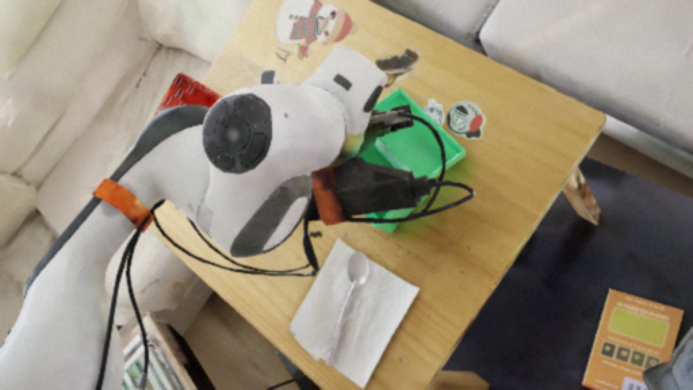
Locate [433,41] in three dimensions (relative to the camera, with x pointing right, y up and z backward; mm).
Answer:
(126, 222, -897)

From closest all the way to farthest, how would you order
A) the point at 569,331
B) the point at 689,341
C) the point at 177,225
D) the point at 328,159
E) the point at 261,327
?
the point at 328,159, the point at 689,341, the point at 261,327, the point at 177,225, the point at 569,331

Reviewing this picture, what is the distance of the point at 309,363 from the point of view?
867 mm

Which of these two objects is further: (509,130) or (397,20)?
(397,20)

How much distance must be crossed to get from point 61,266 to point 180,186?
0.13m

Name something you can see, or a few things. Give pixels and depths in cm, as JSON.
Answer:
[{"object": "white kitchen paper", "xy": [356, 359], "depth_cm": 83.5}, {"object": "silver spoon", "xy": [363, 271], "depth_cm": 85.7}]

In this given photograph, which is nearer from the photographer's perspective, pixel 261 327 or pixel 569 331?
pixel 261 327

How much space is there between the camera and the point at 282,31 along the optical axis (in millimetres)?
1018

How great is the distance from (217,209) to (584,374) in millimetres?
915

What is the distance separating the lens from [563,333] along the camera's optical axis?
4.049ft

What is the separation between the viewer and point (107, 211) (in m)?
0.60

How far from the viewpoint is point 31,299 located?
55.4 cm

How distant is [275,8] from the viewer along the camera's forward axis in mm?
1035

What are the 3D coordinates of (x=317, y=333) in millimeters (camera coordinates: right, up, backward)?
(-41, -194, -867)

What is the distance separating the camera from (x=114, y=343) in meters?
0.56

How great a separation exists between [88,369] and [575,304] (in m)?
0.98

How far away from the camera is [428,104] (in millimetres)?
878

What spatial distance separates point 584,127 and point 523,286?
580 mm
